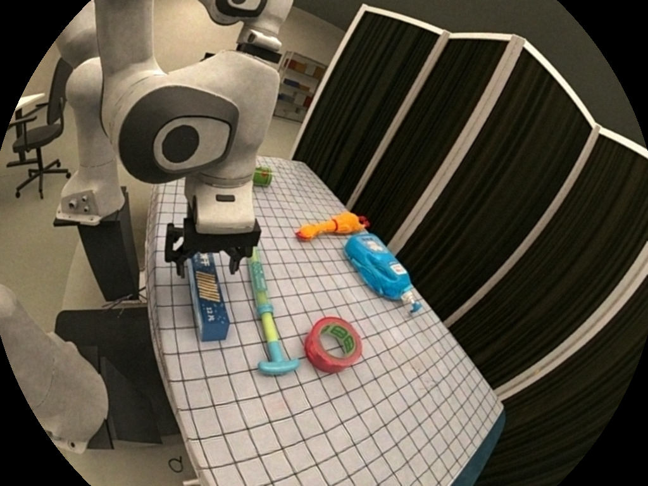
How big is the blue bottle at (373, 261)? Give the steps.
Actual size ≈ 22.7 cm
Edge pixels: (351, 236), (402, 294)
Size in the image = √((402 − 351)² + (294 − 236)²) = 77 px
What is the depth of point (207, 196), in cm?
21.9
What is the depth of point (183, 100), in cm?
12.5
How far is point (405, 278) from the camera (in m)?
0.624
